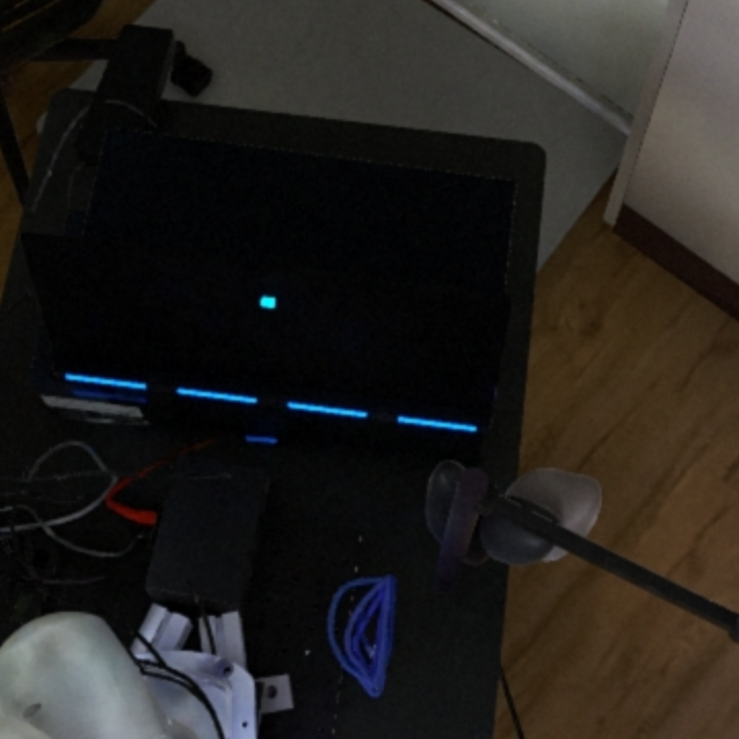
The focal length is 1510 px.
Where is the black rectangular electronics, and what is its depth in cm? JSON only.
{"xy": [173, 247], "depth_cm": 160.0}
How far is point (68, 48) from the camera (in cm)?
252.1
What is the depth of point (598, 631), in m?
2.329
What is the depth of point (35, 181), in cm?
178.2
